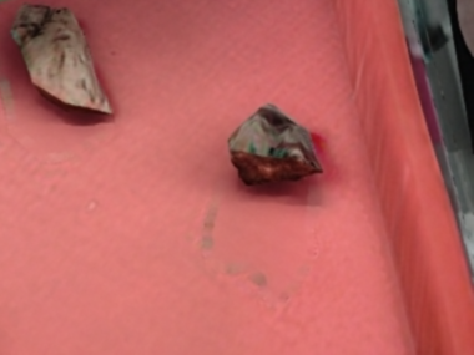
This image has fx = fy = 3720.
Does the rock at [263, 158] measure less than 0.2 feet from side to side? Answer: yes
